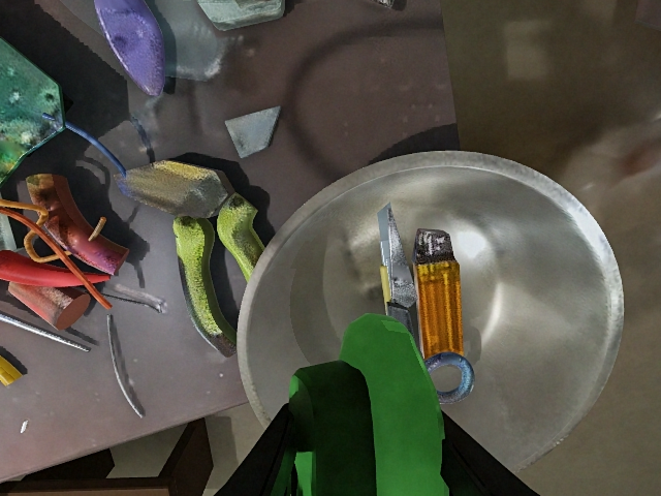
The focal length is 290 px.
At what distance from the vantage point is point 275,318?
6.21 inches

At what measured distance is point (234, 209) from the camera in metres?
0.152

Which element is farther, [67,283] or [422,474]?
[67,283]

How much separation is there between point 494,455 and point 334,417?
13.9cm

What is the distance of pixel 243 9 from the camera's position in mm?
137

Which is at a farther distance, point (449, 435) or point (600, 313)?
point (600, 313)

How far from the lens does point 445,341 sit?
174 mm

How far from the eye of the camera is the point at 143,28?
13.8 cm

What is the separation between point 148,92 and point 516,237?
0.675ft

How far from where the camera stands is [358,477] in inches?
2.77

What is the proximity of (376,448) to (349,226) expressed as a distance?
11.5 centimetres

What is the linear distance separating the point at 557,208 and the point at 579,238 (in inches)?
0.72

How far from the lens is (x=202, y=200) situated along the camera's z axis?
0.153 metres

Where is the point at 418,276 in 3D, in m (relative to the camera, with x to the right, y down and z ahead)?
(0.050, 0.016, 0.165)

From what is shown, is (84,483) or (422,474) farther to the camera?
(84,483)

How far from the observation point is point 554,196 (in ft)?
0.371

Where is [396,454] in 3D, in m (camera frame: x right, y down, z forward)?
(0.016, 0.050, 0.070)

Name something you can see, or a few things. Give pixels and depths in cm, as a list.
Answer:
- flat grey shard [254, 129]: 15.6 cm
- reddish brown handle [60, 205]: 15.1 cm
- orange rectangular block [438, 286]: 16.6 cm
- green handled pliers [198, 183]: 15.1 cm
- red handled screwdriver [2, 315]: 17.3 cm
